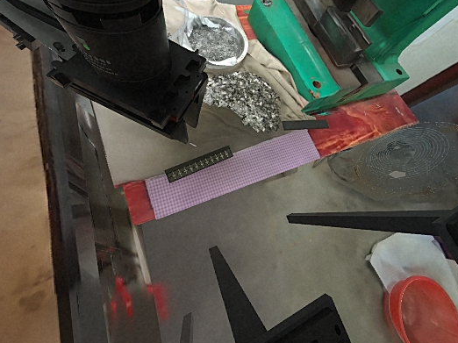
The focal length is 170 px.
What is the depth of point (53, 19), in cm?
11.4
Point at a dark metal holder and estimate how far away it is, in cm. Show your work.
Position in the image: (338, 34)
Endpoints: (324, 12), (360, 60)
Apparent span = √((360 - 324)² + (60 - 12)²) = 60 px
Real span ≈ 10.4 cm
Depth = focal length × real span / apparent span = 170 × 10.4 / 60 = 29.5 cm
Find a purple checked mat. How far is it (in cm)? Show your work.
Position in the image: (226, 181)
Endpoints: (151, 200), (314, 146)
Apparent span = √((314 - 151)² + (200 - 146)²) = 172 px
Real span ≈ 26.2 cm
Depth = focal length × real span / apparent span = 170 × 26.2 / 172 = 25.9 cm
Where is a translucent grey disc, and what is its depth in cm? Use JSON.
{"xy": [390, 167], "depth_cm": 80.8}
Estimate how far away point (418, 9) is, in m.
0.266
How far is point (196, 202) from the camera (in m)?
0.218
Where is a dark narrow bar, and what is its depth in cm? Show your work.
Position in the image: (199, 164)
Endpoints: (166, 177), (230, 150)
Apparent span = √((230 - 166)² + (177 - 150)²) = 69 px
Real span ≈ 9.3 cm
Depth = focal length × real span / apparent span = 170 × 9.3 / 69 = 22.9 cm
